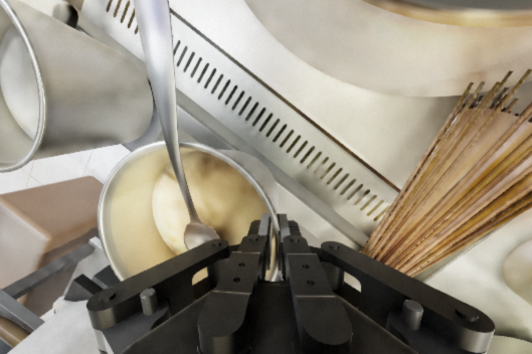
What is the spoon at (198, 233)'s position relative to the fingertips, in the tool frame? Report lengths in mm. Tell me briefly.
Estimate: 61mm to the left, 15mm down and 19mm forward.
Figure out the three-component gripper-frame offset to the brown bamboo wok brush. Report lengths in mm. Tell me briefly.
Estimate: 154mm to the right, 29mm up and 51mm forward.
